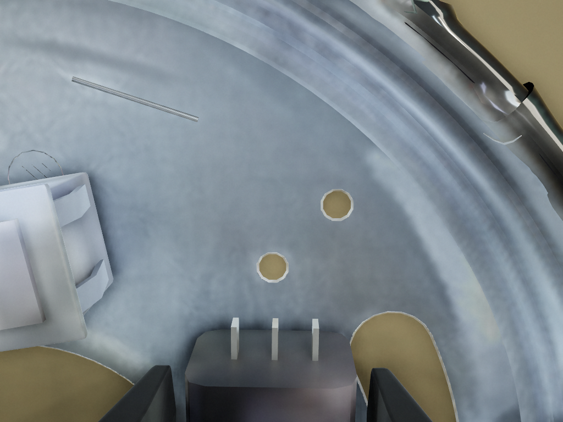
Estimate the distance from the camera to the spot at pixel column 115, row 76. 10.2 cm.
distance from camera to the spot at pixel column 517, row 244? 10.1 cm.
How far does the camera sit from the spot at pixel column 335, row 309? 11.2 cm.
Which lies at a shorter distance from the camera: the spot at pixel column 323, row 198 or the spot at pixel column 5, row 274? The spot at pixel column 5, row 274.
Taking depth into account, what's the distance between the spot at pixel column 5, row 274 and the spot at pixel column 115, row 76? 3.9 cm.
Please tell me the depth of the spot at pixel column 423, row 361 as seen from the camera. 11.5 cm.
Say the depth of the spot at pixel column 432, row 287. 11.0 cm.
